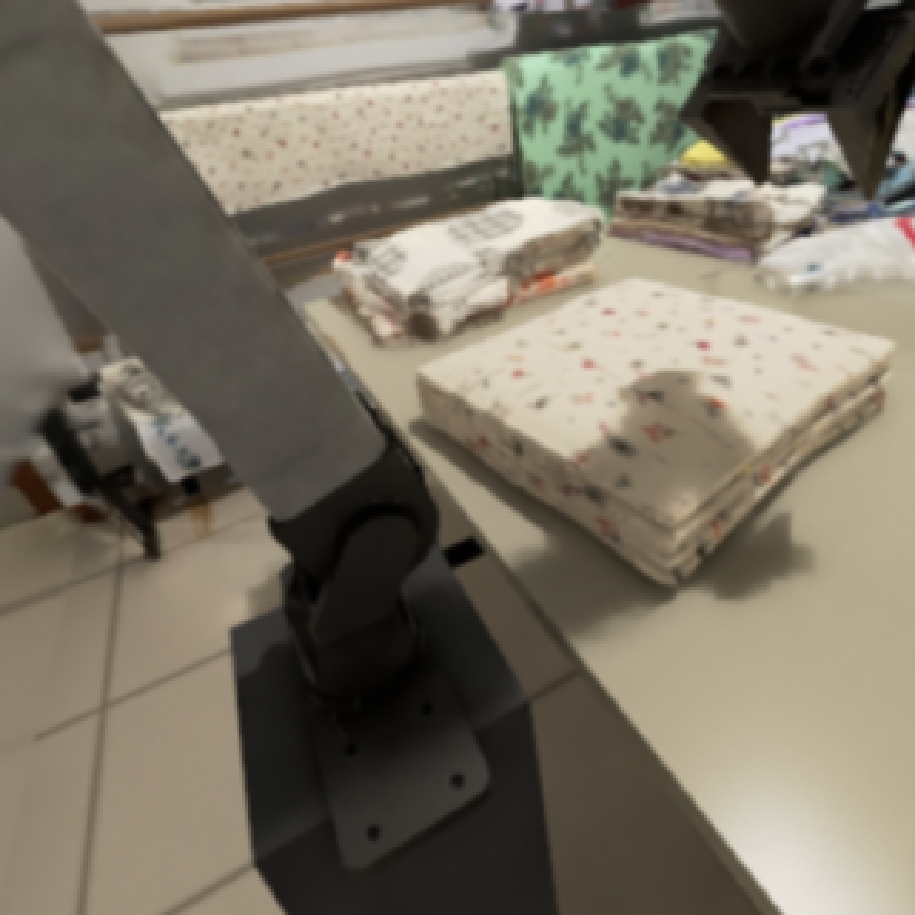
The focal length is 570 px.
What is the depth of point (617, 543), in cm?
37.2
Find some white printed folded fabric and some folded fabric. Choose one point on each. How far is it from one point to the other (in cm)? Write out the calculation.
White printed folded fabric: pixel (420, 275), depth ≈ 73.7 cm
Folded fabric: pixel (776, 209), depth ≈ 81.4 cm
Gap across the image ≈ 51.3 cm
Depth gap = 81.4 − 73.7 = 7.7 cm
Straight-line distance = √(gap across the image² + depth gap²) = √(51.3² + 7.7²) = 51.9 cm
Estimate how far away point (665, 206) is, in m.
0.963
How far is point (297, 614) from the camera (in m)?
0.282
